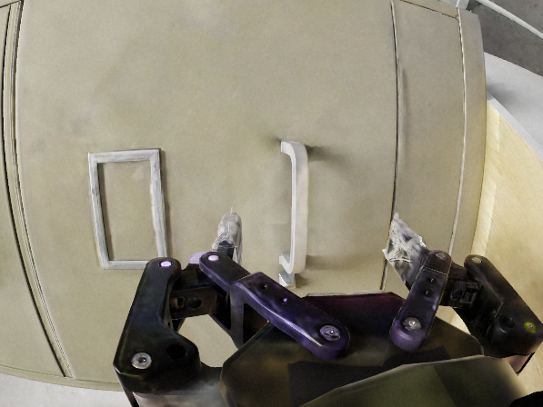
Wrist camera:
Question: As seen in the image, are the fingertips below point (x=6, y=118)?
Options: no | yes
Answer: yes

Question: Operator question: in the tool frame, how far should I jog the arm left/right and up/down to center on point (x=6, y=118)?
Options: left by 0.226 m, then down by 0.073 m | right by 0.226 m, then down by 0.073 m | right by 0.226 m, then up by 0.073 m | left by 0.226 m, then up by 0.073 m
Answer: left by 0.226 m, then up by 0.073 m

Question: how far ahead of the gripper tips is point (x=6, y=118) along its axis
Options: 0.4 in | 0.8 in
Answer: 0.8 in

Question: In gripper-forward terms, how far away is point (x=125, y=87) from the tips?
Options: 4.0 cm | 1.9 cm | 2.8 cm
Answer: 4.0 cm

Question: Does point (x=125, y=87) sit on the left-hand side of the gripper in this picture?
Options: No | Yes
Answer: Yes

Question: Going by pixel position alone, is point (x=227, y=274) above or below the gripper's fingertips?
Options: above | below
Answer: below

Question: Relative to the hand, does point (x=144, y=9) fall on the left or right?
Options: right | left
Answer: left

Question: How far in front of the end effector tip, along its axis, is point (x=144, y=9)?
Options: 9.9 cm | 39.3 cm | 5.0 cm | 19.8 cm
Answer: 5.0 cm

